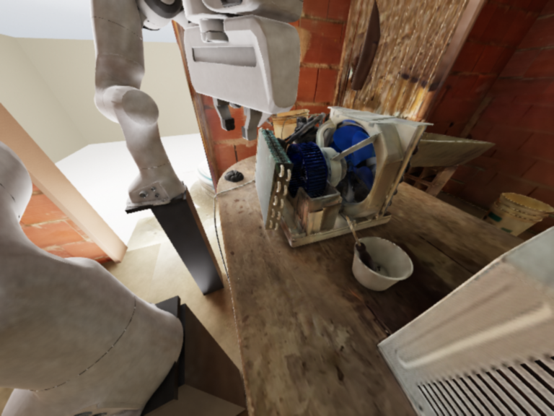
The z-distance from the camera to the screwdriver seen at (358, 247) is 0.368 m.
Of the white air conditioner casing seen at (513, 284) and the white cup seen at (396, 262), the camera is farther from the white cup.
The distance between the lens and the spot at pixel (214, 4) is 0.149 m.
